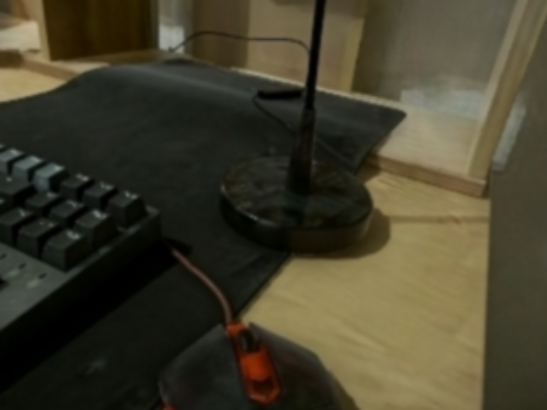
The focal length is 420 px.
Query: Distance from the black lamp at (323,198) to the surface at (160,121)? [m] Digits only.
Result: 0.243
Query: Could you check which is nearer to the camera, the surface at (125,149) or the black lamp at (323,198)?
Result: black lamp at (323,198)
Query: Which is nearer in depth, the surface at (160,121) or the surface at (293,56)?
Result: surface at (160,121)
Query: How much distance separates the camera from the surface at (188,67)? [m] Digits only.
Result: 0.672
